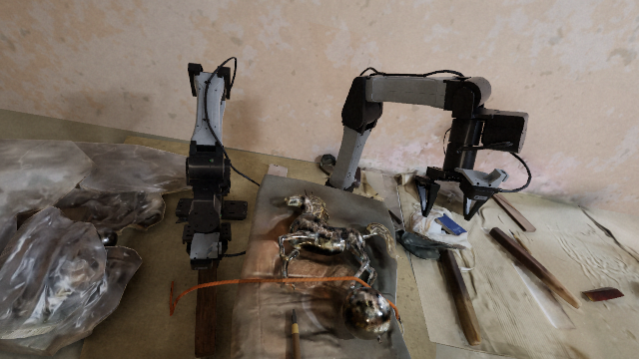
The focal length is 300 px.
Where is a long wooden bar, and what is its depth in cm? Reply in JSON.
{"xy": [460, 290], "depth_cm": 82.4}
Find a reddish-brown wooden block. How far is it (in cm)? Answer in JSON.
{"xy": [210, 309], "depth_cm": 63.1}
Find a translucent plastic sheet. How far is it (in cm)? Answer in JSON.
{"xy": [138, 170], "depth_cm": 92.1}
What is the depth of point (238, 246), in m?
0.833
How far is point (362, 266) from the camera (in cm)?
50.1
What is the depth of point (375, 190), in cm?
116.0
